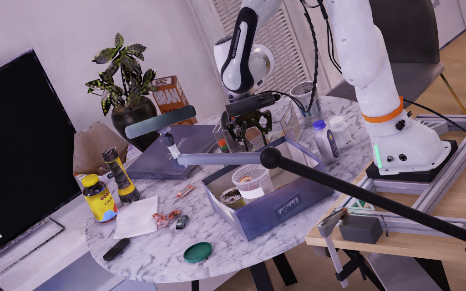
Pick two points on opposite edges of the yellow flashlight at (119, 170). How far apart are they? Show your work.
Physical size ~ 20.0 cm
Opposite edges: (110, 148), (132, 202)
Apparent size = sqrt((132 - 110)**2 + (202 - 148)**2) = 58 px
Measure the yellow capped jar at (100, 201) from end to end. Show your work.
Physical size ~ 13.8 cm
Opposite edges: (92, 185), (110, 220)
Apparent size = sqrt((110 - 92)**2 + (220 - 185)**2) = 39 px
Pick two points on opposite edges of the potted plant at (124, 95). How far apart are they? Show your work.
Physical size ~ 27.2 cm
Opposite edges: (103, 113), (157, 69)
Apparent size = sqrt((157 - 103)**2 + (113 - 69)**2) = 70 px
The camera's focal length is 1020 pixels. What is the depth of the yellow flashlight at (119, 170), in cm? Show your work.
Distance = focal length * physical size / apparent size = 1020 * 20.0 / 58 = 351.7 cm
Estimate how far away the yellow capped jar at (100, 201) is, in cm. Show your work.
Distance = focal length * physical size / apparent size = 1020 * 13.8 / 39 = 360.9 cm
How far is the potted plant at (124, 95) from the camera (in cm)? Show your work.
Distance = focal length * physical size / apparent size = 1020 * 27.2 / 70 = 396.3 cm
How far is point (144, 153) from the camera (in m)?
3.707
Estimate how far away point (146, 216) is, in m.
3.346
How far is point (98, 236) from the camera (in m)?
3.347
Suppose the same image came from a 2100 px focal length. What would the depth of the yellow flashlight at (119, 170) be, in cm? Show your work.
Distance = focal length * physical size / apparent size = 2100 * 20.0 / 58 = 724.1 cm
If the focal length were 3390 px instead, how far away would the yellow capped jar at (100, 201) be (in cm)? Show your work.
Distance = focal length * physical size / apparent size = 3390 * 13.8 / 39 = 1199.5 cm
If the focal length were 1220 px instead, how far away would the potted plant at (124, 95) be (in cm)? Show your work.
Distance = focal length * physical size / apparent size = 1220 * 27.2 / 70 = 474.1 cm
